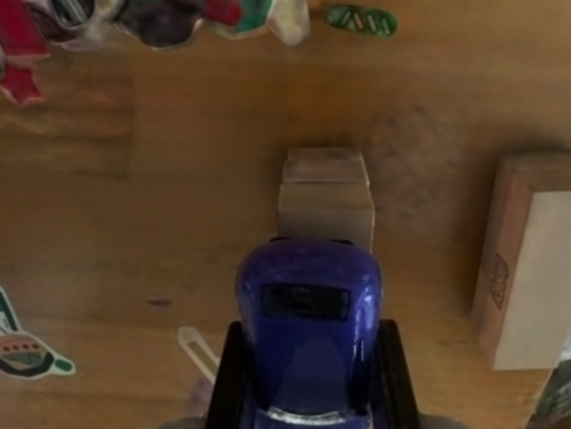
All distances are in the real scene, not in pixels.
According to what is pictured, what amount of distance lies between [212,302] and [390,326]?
0.317 feet

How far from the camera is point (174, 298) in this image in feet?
0.60

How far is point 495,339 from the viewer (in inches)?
5.93

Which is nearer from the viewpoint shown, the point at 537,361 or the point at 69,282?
the point at 537,361

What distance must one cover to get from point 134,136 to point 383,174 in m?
0.09

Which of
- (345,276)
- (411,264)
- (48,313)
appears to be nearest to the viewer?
(345,276)

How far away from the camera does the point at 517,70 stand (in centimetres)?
12.9

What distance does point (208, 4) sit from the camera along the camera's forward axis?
12.5 centimetres

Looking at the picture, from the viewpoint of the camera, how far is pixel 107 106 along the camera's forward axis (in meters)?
0.14

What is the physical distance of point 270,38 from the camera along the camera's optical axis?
0.13 m

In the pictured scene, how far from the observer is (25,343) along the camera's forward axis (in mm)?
202

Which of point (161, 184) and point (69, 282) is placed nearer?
point (161, 184)

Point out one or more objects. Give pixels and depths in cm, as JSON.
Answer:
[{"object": "blue toy car", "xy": [294, 323], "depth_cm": 9.1}, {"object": "wooden block", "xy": [548, 296], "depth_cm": 13.7}]

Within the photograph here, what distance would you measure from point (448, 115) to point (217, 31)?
78mm

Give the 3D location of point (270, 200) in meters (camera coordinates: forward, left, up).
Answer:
(0.158, 0.005, 0.005)

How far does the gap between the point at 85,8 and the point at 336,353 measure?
0.390 feet

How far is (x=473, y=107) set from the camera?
5.36 inches

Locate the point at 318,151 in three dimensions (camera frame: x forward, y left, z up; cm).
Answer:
(14.2, -1.1, 2.1)
